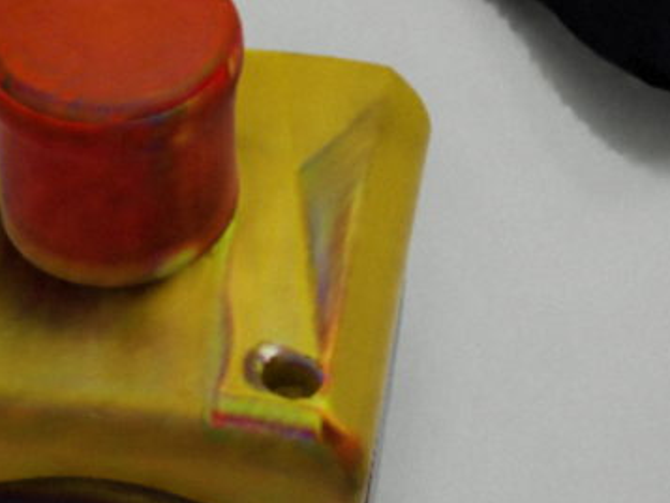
spatial distance the emergency stop button seen at 109,391 to pixel 597,134:
0.14 m
depth order the emergency stop button seen at 109,391 vs pixel 663,87 - farther:
pixel 663,87
lens-to-pixel 96,181 distance:
0.36 m
